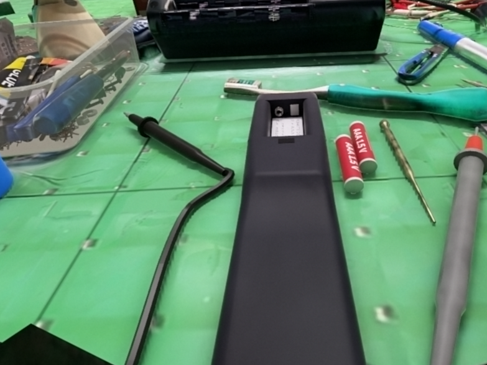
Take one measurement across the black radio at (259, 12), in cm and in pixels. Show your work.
Physical size ≈ 22.9 cm
Endpoints: (146, 17), (386, 7)
Apparent size = √((386 − 146)² + (17 − 7)²) = 240 px
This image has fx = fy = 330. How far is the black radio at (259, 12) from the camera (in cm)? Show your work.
Distance from the camera = focal length × physical size ÷ apparent size = 330 × 22.9 ÷ 240 = 31.5 cm
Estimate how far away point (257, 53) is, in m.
0.348
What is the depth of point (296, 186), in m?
0.152
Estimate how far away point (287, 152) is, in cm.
16.9
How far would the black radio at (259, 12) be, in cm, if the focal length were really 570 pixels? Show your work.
Distance from the camera = focal length × physical size ÷ apparent size = 570 × 22.9 ÷ 240 = 54.4 cm
